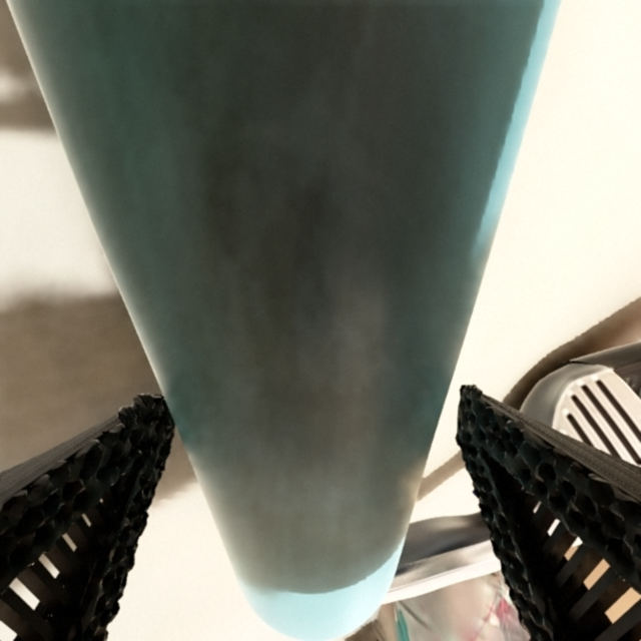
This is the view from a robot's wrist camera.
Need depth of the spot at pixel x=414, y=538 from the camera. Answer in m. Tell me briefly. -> Maybe 0.229 metres.
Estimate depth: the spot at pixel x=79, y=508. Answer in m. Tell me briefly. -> 0.061 metres, roughly.
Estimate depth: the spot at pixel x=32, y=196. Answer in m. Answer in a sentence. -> Its depth is about 0.073 metres.
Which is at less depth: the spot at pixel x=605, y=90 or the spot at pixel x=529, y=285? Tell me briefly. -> The spot at pixel x=605, y=90, it seems.
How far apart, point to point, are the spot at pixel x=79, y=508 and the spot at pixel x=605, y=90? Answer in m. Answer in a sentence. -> That's roughly 0.241 metres.
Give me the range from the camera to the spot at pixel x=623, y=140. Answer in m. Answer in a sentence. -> I'd estimate 0.163 metres.
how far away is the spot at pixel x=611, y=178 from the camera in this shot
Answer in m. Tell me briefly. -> Roughly 0.175 metres from the viewpoint.
